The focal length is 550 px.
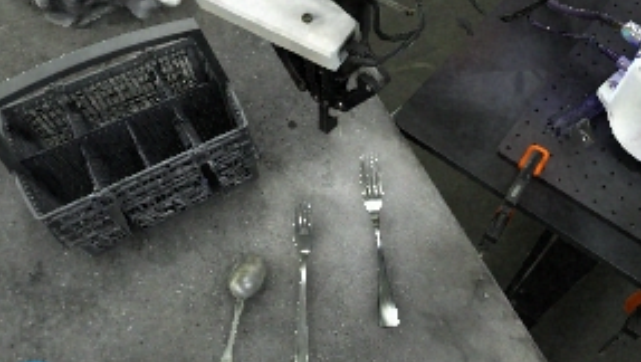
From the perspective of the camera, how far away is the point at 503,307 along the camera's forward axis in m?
0.605

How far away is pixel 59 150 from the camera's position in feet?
2.002

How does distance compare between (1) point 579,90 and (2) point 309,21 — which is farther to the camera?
(1) point 579,90

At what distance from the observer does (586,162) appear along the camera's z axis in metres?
0.666

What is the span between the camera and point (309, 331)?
61.3 centimetres

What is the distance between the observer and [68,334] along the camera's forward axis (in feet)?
2.084

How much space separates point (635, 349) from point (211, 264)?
4.450 ft

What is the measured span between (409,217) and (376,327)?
0.139 meters

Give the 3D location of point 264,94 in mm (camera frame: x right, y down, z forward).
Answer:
(-70, -119, 767)

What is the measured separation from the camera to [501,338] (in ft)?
1.934

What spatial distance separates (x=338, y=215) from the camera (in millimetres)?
675

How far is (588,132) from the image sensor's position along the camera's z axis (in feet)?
2.217

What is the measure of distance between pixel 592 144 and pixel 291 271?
421mm

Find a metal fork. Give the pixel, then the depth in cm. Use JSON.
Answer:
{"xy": [304, 246], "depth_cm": 65.6}

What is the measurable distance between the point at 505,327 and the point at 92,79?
537mm

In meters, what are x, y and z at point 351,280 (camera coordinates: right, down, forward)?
(0.041, 0.114, 0.635)

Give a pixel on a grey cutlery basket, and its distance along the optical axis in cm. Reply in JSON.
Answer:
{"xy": [110, 146], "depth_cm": 64.0}
